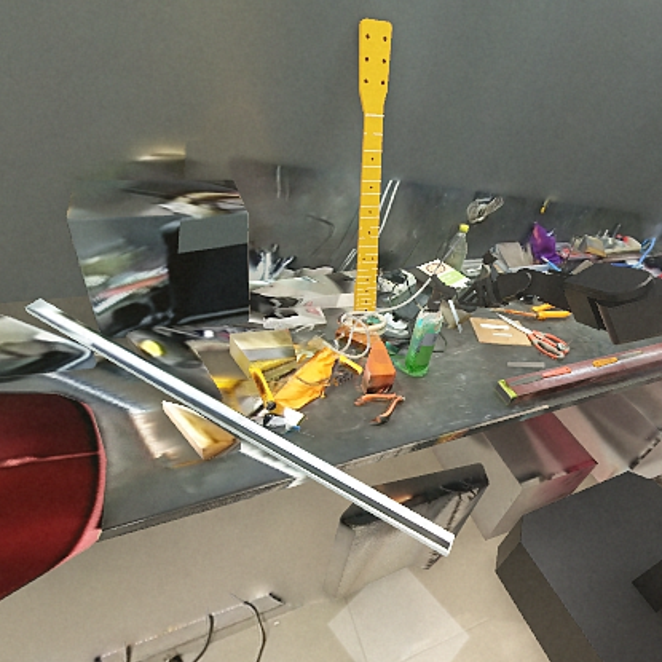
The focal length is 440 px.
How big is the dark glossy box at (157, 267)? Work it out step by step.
Actual span: about 31.1 cm
Endpoints: (157, 180), (157, 327)
Span in pixels = 327 - 180 = 147 px
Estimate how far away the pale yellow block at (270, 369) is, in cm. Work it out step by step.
Actual span: about 10.9 cm
Endpoints: (244, 372), (296, 368)
Span in pixels = sqrt((296 - 244)^2 + (372 - 368)^2) = 52 px
Depth = focal length * actual span / span in pixels = 440 * 10.9 / 52 = 92.2 cm
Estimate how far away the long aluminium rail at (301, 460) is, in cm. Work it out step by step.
Actual span: about 93.4 cm
Endpoints: (28, 304), (451, 546)
Span in pixels = sqrt((451 - 28)^2 + (546 - 304)^2) = 487 px
Depth = focal length * actual span / span in pixels = 440 * 93.4 / 487 = 84.4 cm
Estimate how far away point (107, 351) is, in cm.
85.3
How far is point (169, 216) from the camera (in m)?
0.83
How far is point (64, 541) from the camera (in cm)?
62.3
